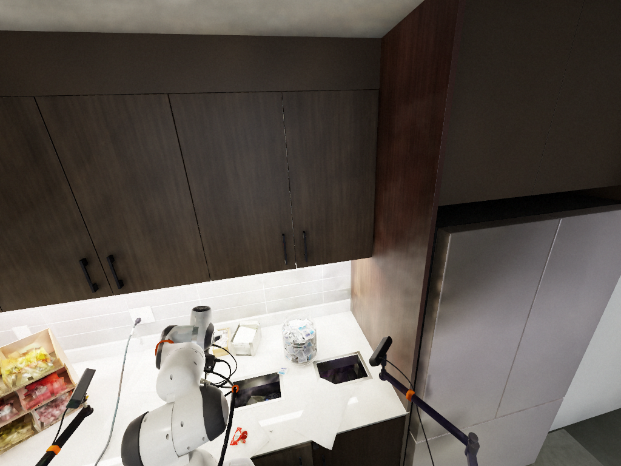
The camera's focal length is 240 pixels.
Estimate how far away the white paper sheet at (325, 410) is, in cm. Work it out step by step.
Actual size ≈ 27.3 cm
Opposite edges: (312, 440), (337, 385)
Size in pixels = √((337 − 312)² + (440 − 385)²) = 60 px
Distance = focal length × actual size / size in pixels = 240 × 27.3 / 60 = 109.2 cm
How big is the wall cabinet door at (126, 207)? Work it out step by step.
Actual size ≈ 78.8 cm
Opposite edges: (101, 95), (146, 290)
Size in pixels = √((146 − 101)² + (290 − 95)²) = 200 px
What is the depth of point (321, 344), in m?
1.53
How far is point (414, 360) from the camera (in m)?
1.01
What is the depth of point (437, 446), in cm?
123.4
